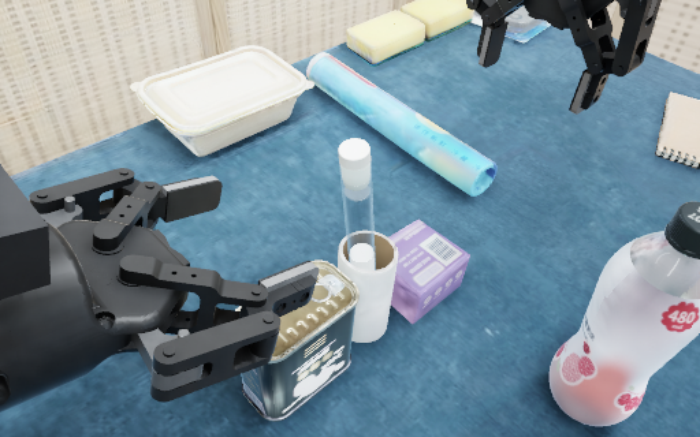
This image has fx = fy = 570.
Q: distance from camera to the transparent tube at pixel [356, 189]? Tell me briefly.
A: I'd estimate 14.6 inches.
Q: Need depth of the blue cling film roll at pixel [356, 100] from the camera. Tell me briefly.
A: It's 28.3 inches away.
Q: Range to the plastic bottle at pixel [594, 391]? Tell me briefly.
A: Looks like 16.5 inches.
Q: distance from camera to the purple box at pixel [416, 280]? Tell me briefly.
A: 19.5 inches from the camera.
Q: I need to know which of the surface at [410, 85] and the lidded food container at pixel [207, 148] is farther from the camera. Tell me briefly.
A: Farther: the surface at [410, 85]
Q: Give me the range from the camera to the surface at [159, 37]. Tell me briefly.
A: Looks like 42.7 inches.
Q: Tell me: the surface at [536, 262] or the surface at [300, 8], which is nearer the camera? Tell me briefly.
A: The closer one is the surface at [536, 262].
Q: Find how much deeper the surface at [669, 37] is than the surface at [190, 305] in this image. Tell me briefly.
A: The surface at [669, 37] is farther by 25.6 inches.
